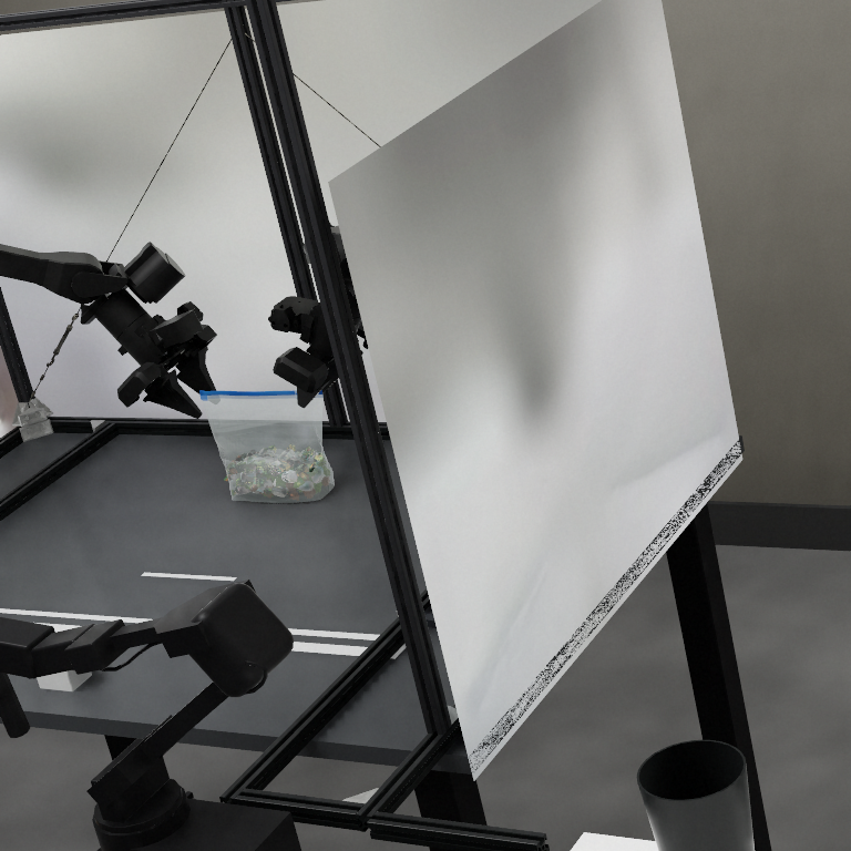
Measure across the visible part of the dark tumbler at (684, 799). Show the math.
Physical span ≈ 8.7 cm
Opposite edges: (643, 803), (748, 793)
Apparent span = √((748 - 643)² + (803 - 793)²) = 105 px
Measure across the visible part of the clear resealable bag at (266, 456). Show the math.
Physical span ≈ 15.6 cm
Opposite edges: (266, 391), (267, 502)
Apparent span = √((267 - 266)² + (502 - 391)²) = 111 px
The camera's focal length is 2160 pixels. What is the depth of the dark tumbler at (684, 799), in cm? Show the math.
Depth = focal length × physical span / apparent span = 2160 × 8.7 / 105 = 179.0 cm
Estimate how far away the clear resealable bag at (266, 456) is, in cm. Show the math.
Depth = focal length × physical span / apparent span = 2160 × 15.6 / 111 = 303.6 cm
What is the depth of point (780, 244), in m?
3.865
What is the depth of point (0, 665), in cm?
211.9
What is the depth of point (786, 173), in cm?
379.9
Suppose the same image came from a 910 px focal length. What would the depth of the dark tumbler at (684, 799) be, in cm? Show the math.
Depth = focal length × physical span / apparent span = 910 × 8.7 / 105 = 75.4 cm
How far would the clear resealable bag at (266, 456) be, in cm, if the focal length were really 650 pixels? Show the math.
Depth = focal length × physical span / apparent span = 650 × 15.6 / 111 = 91.4 cm
